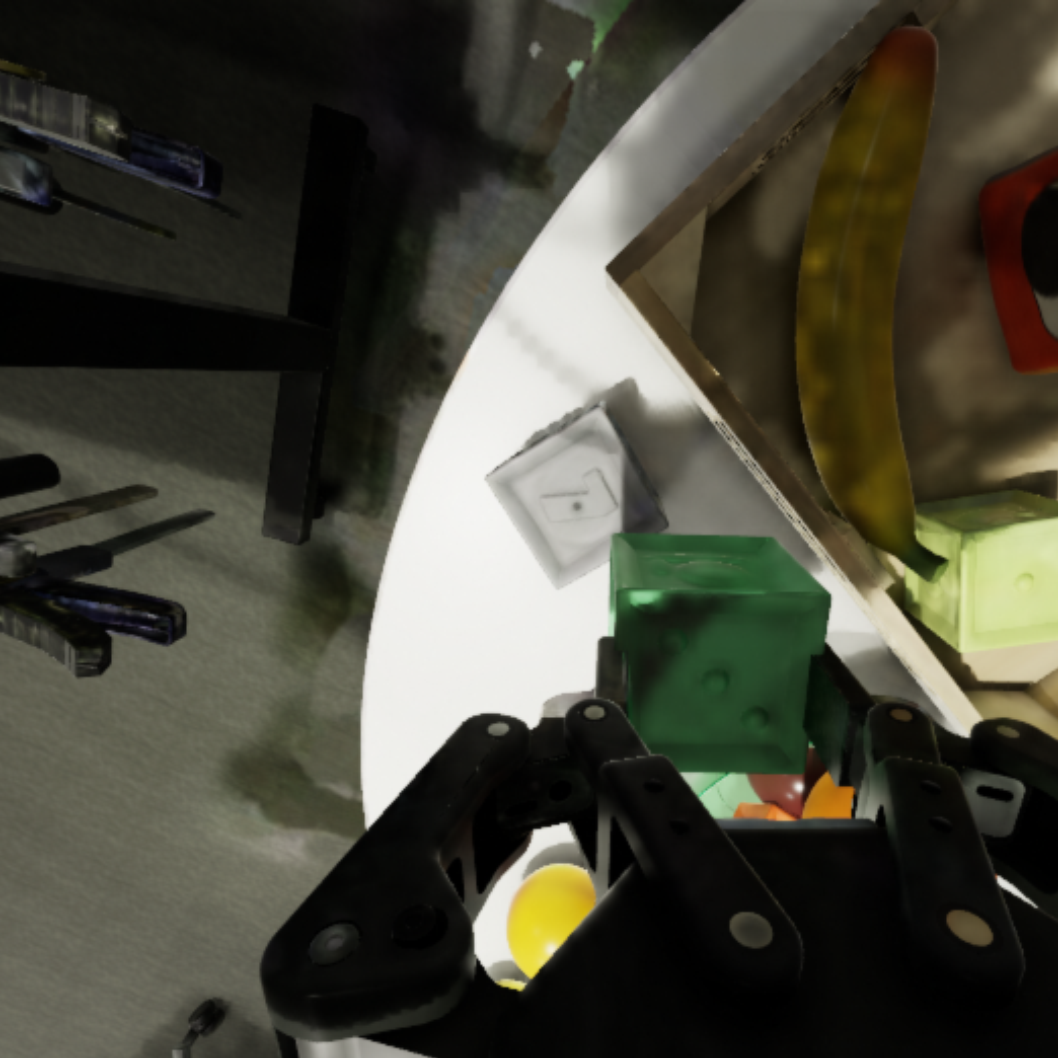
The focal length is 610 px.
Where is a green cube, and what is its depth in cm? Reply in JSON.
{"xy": [718, 651], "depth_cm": 15.9}
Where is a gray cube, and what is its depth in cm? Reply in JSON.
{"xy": [564, 536], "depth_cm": 24.9}
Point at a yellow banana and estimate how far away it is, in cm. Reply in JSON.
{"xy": [874, 461], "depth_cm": 24.6}
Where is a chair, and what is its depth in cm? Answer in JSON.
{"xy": [209, 1022], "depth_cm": 137.3}
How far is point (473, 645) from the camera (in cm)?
31.9
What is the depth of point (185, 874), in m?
1.297
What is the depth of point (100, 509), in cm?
38.5
